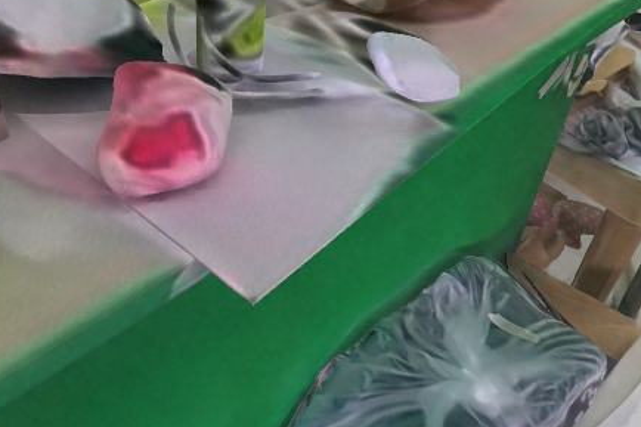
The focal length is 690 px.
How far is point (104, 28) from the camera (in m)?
0.41
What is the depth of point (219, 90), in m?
0.39
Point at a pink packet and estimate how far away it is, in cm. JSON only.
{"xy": [189, 120], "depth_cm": 35.5}
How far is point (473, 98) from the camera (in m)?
0.42
